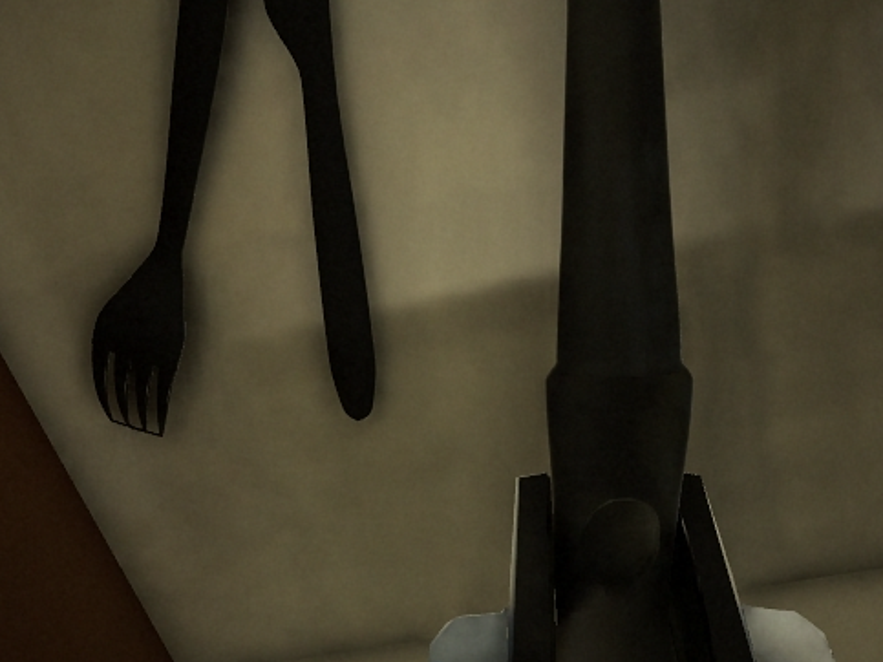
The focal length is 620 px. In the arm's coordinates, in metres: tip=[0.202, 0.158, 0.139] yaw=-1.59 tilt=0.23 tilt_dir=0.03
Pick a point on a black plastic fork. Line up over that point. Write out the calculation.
Black plastic fork: at (154, 331)
Spot straight below the gripper: (587, 381)
Gap right in the picture ≈ -0.113 m
Gap up in the picture ≈ 0.019 m
Picture right, in the arm's axes = (cos(yaw), sin(yaw)) = (cos(-1.59), sin(-1.59)) = (-0.019, -1.000)
Picture up, in the arm's axes = (-sin(yaw), cos(yaw)) = (1.000, -0.019)
Move = gap right × picture right + gap up × picture up = -0.113 × (-0.019, -1.000) + 0.019 × (1.000, -0.019) = (0.021, 0.113) m
Goal = tip + move = (0.202, 0.158) + (0.021, 0.113) = (0.223, 0.271) m
Length of the move = √(0.021² + 0.113²) = 0.115 m
Lined up before moving (within 0.02 m)? 0.115 ≥ 0.02, so no
